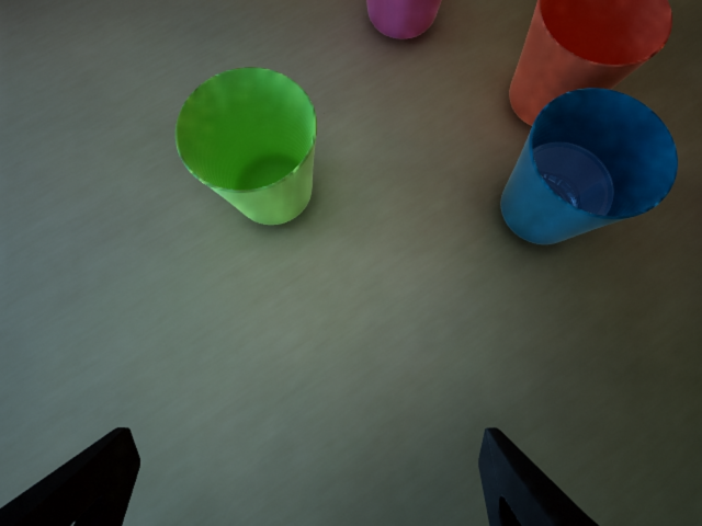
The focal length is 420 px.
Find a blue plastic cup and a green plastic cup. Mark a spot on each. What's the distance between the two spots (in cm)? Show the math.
Blue plastic cup: pixel (614, 173), depth ≈ 26.2 cm
Green plastic cup: pixel (263, 138), depth ≈ 29.2 cm
Difference across the image ≈ 22.8 cm
Depth difference = 29.2 - 26.2 = 3.0 cm
Straight-line distance = √(difference across the image² + depth difference²) = √(22.8² + 3.0²) = 23.0 cm
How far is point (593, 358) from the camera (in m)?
0.279
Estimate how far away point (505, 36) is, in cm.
34.5
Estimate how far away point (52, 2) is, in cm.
35.9
